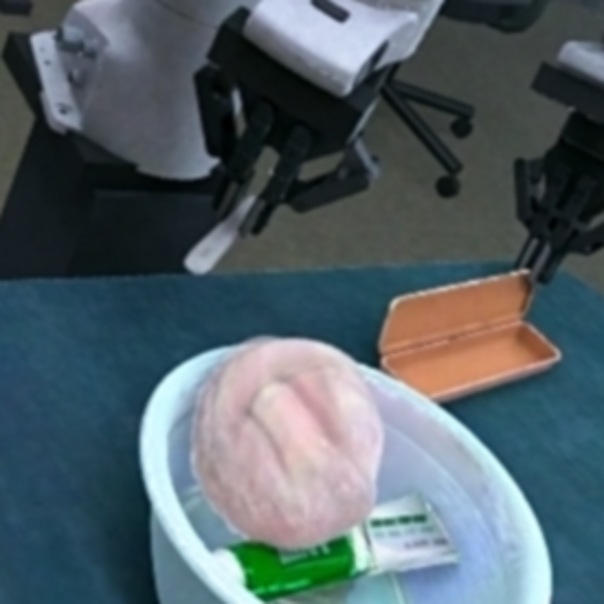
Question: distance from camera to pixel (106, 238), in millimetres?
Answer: 1142 millimeters

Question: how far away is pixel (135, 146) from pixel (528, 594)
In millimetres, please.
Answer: 520 millimeters

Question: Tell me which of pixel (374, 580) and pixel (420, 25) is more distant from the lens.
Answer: pixel (374, 580)

